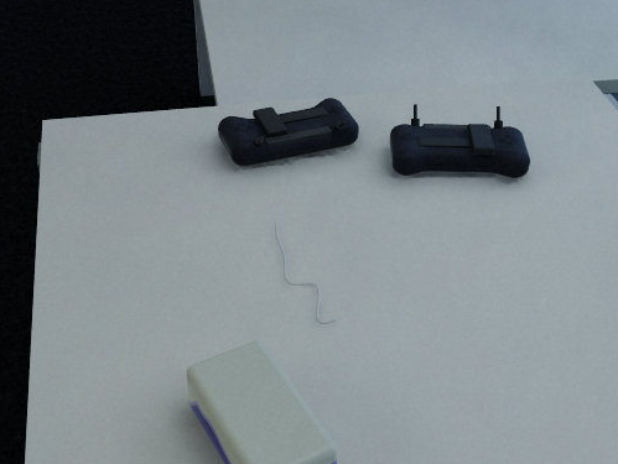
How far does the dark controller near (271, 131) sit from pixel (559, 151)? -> 387 mm
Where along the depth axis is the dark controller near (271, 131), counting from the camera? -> 1172 mm
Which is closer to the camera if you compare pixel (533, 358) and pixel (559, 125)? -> Pixel (533, 358)
